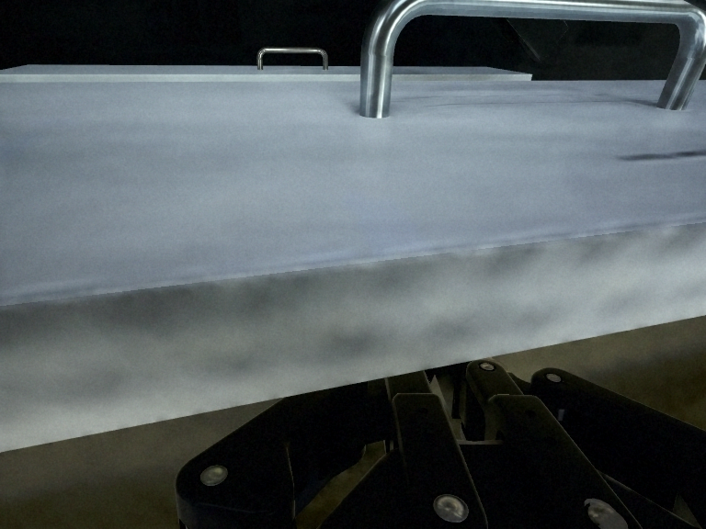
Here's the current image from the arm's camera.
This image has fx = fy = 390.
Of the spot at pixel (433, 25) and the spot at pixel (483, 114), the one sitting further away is the spot at pixel (433, 25).
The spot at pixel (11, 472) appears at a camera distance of 186 millimetres.
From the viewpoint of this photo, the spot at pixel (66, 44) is 660 millimetres away.
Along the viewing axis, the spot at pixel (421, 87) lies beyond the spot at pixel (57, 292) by 115 millimetres.
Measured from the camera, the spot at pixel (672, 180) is 65 millimetres away.
